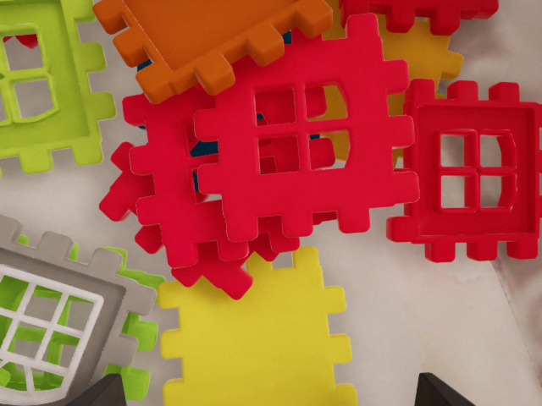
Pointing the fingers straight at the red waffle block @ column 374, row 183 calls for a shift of 26 mm to the right and 51 mm up.
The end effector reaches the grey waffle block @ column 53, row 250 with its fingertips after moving 59 mm to the left, 30 mm up and 19 mm forward.
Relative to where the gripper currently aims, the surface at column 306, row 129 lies 9 mm to the right and 63 mm up.
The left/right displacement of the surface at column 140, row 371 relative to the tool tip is 39 mm to the left.
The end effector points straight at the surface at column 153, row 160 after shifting 32 mm to the left and 54 mm up.
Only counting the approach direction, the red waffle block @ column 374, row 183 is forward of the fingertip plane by 17 mm.
